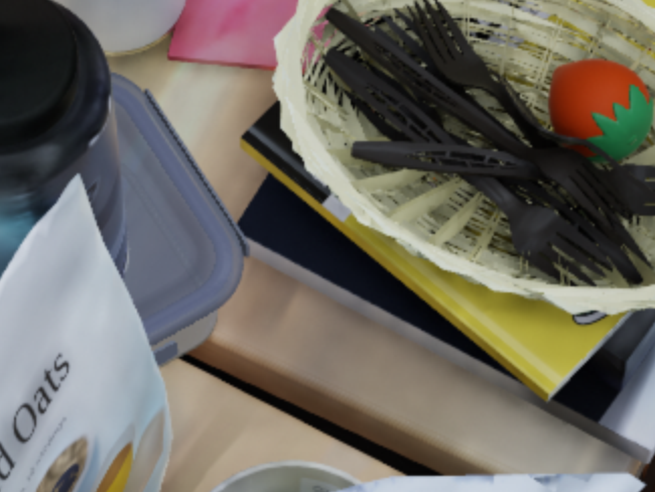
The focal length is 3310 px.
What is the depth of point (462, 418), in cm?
155.0
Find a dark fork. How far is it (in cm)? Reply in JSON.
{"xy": [551, 160], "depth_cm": 147.7}
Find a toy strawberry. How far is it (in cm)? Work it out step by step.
Pixel: (623, 111)
Opposite edges: (550, 80), (650, 127)
Apparent size = √((650 - 550)² + (127 - 80)²) = 110 px
Real size ≈ 5.1 cm
Depth = focal length · real size / apparent size = 3310 · 5.1 / 110 = 153.5 cm
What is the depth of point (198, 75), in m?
1.618
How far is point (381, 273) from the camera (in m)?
1.556
